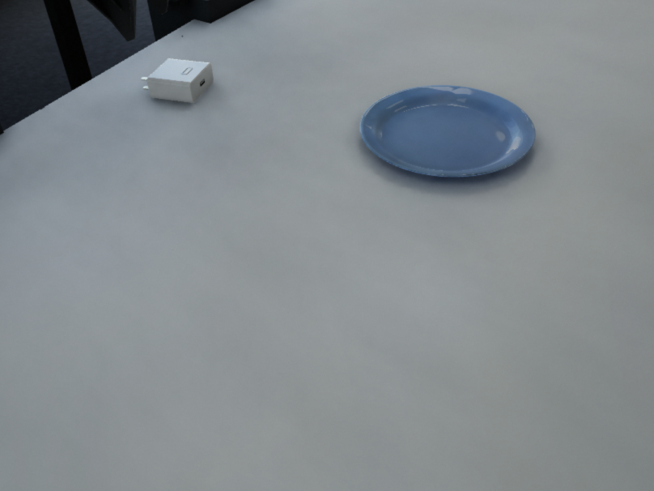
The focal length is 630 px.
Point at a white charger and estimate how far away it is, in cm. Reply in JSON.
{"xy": [179, 80], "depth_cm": 75.5}
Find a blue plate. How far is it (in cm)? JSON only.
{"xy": [441, 115], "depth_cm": 69.2}
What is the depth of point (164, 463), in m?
0.403
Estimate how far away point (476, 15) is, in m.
0.895
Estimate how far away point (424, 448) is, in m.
0.396
